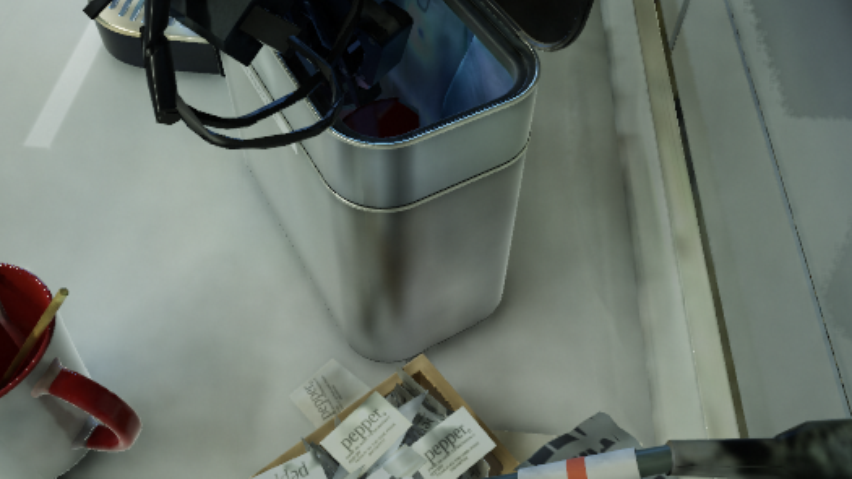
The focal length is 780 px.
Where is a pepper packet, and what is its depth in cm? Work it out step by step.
Pixel: (362, 447)
Edge pixels: (338, 460), (392, 407)
Size in the image = sqrt((392 - 338)**2 + (460 - 407)**2) = 76 px
True size ~ 3.9 cm
Distance from the camera = focal length * true size / size in the image = 780 * 3.9 / 76 = 40.0 cm
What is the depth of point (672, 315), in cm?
47.8
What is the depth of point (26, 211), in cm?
57.6
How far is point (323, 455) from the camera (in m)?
0.41
